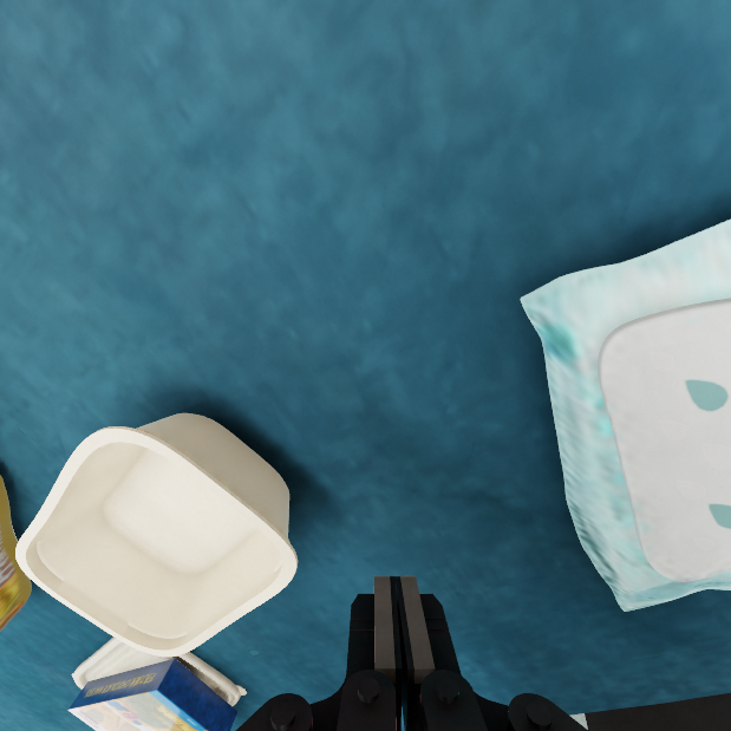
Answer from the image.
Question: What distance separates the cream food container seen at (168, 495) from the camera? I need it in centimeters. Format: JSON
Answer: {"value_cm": 28.7}

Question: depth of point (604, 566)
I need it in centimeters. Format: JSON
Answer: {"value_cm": 21.4}

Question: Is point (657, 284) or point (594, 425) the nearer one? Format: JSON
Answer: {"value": "point (657, 284)"}

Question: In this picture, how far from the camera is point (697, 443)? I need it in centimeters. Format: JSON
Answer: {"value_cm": 15.8}

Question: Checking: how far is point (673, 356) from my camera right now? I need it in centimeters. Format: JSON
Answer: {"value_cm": 14.6}

